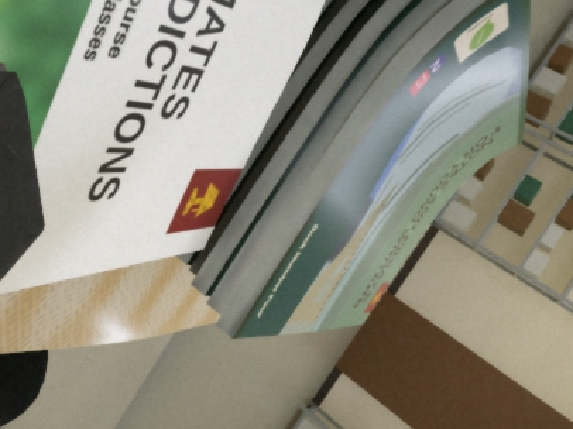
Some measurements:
Need the left-right offset of the schoolbook at pixel (345, 24) wrt the fingertips. (Unit: centimetres) Return JSON. Positive means right. -> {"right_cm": 1.3}
How far away is the green textbook at pixel (319, 240) from the hand's fingertips? (Unit: centimetres) Return JSON. -> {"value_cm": 21.6}
Up or down, going by the wrist camera, to point the end effector at the point at (122, 216)? Return JSON. -> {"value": "down"}
Check the wrist cam and decide if the hand goes up or down to aim at the point at (164, 203). Return JSON. -> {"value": "down"}
